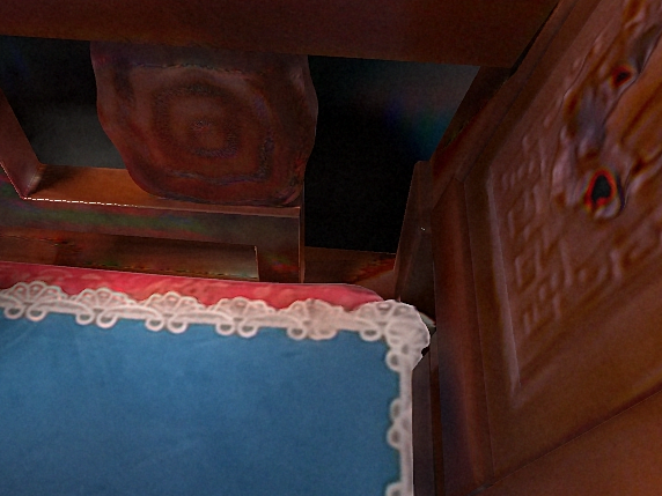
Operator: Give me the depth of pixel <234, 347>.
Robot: about 15.4 inches
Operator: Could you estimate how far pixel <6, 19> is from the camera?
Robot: about 10.9 inches
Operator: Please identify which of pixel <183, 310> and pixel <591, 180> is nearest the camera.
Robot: pixel <591, 180>
